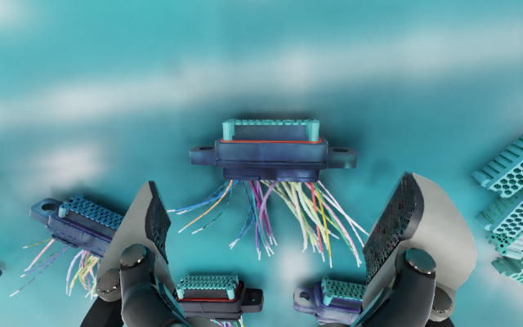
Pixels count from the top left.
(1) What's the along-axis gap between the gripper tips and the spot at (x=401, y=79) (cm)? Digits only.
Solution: 3.1
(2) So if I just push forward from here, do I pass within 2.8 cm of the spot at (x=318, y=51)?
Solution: No.
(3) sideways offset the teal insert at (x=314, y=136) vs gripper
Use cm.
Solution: 2.1 to the right
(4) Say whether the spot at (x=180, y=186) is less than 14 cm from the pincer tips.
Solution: Yes.
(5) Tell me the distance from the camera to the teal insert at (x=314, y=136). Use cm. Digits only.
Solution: 12.1
